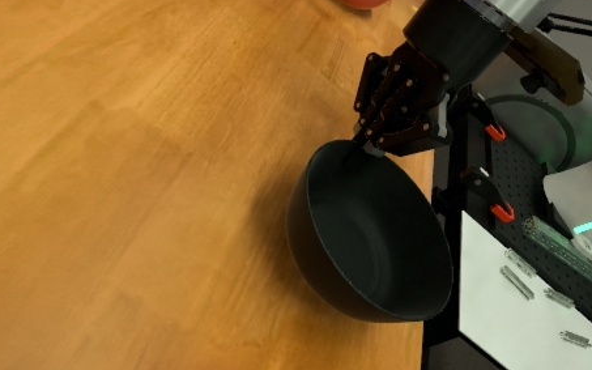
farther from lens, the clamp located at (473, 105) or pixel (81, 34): The clamp located at (473, 105)
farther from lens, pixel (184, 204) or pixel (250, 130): Pixel (250, 130)
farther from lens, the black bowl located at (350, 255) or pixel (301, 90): Pixel (301, 90)
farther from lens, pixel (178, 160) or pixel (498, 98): Pixel (498, 98)
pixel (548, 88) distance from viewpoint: 406 mm
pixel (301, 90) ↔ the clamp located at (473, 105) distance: 400 mm
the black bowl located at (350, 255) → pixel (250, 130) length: 167 mm
